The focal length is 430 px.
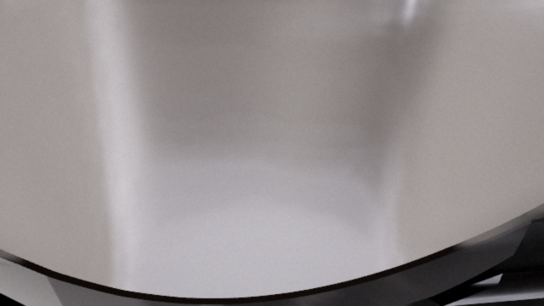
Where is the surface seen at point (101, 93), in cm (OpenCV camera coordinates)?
(-3.0, -1.0, 7.5)

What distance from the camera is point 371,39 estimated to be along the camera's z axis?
0.259 feet

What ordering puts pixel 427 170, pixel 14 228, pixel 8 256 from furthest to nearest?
1. pixel 427 170
2. pixel 14 228
3. pixel 8 256

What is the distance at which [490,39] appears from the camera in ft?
0.20

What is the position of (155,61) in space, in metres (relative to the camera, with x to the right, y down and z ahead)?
(-0.021, -0.017, 0.078)

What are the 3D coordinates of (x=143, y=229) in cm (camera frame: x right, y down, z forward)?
(-3.0, 1.8, 10.0)

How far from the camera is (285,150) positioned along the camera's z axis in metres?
0.10

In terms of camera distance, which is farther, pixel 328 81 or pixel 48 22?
pixel 328 81

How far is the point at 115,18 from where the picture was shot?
0.07 meters

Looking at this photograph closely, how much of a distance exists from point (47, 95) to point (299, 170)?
0.06m

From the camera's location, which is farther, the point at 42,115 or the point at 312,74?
the point at 312,74

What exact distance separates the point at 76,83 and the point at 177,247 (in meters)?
0.05

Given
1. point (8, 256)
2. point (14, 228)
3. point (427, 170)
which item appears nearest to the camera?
point (8, 256)

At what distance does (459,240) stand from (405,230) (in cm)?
2.0

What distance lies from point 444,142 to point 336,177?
1.22 inches

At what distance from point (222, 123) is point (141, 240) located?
0.115 feet

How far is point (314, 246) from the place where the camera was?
0.12 m

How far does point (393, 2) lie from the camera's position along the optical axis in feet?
0.24

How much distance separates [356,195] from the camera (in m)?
0.10

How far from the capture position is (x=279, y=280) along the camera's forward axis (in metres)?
0.13

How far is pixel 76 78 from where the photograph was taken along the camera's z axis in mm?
69

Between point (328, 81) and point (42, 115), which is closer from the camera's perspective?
point (42, 115)

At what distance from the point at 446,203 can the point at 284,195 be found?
41 mm
